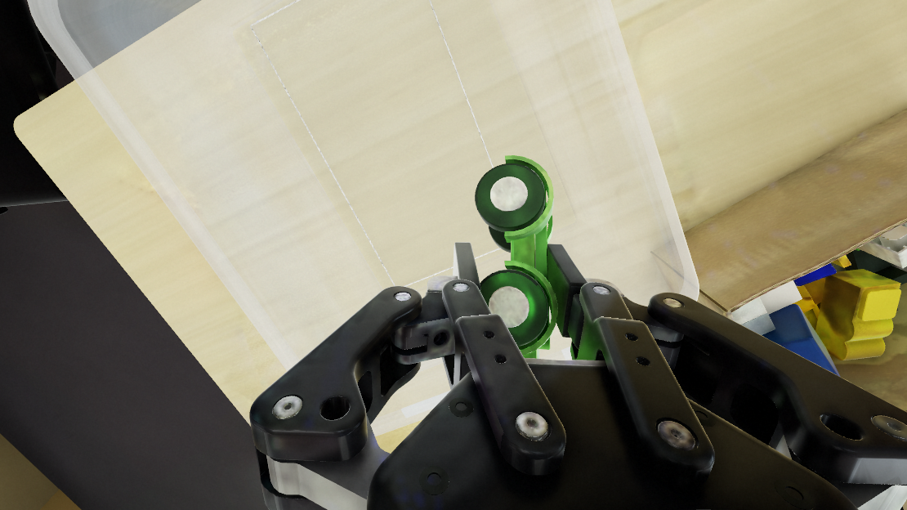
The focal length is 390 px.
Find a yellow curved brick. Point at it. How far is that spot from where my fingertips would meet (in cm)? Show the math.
Where the fingertips would meet: pixel (508, 262), depth ≈ 17.1 cm
Yellow curved brick: pixel (860, 334), depth ≈ 32.0 cm
Ahead = object depth − fingertip depth = 32.0 − 17.1 = 14.9 cm
Right of the fingertips ≈ 31.8 cm
Down from the fingertips ≈ 7.5 cm
Straight-line distance = √(ahead² + right² + down²) = √(14.9² + 31.8² + 7.5²) = 35.9 cm
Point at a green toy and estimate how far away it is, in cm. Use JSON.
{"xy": [519, 199], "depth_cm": 16.0}
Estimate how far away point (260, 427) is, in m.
0.076
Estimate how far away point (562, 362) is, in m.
0.097
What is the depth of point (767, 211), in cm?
32.6
